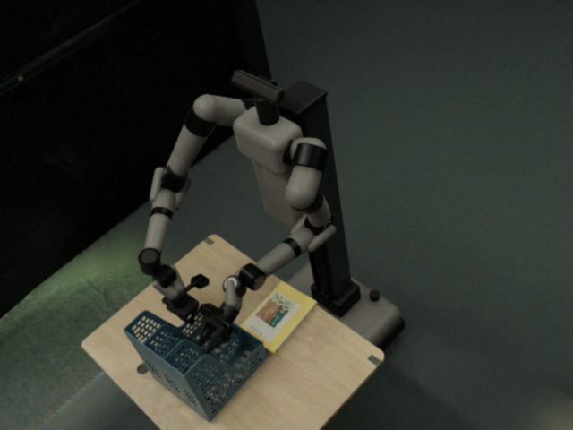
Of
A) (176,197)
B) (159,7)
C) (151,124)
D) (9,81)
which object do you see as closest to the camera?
(176,197)

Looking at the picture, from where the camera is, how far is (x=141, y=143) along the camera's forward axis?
128.13 inches

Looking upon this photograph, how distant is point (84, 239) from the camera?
326.4 cm

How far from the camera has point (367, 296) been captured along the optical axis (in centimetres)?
262.5

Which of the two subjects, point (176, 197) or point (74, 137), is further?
point (74, 137)

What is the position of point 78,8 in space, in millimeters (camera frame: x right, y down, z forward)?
(-863, -856, 2703)

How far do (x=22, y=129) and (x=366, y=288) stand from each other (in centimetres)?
160.2

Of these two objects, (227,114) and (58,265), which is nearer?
(227,114)

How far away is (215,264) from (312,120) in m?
0.665

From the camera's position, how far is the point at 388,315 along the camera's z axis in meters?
2.552

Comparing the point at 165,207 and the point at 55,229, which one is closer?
the point at 165,207

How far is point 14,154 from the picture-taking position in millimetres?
2813

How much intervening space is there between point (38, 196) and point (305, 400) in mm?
1735

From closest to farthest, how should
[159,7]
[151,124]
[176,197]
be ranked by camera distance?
1. [176,197]
2. [159,7]
3. [151,124]

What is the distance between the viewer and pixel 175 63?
3226mm

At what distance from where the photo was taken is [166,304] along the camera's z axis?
195.1 cm

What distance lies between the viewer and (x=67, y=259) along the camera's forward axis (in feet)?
10.621

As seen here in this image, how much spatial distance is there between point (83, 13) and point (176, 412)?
1722 mm

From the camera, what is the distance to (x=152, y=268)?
1863 mm

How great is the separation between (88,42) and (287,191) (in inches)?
54.15

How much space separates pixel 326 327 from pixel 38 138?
1602mm

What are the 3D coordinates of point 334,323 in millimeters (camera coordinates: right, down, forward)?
(149, 339, 2034)

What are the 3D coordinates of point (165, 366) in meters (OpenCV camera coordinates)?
(-0.327, 0.409, 1.757)
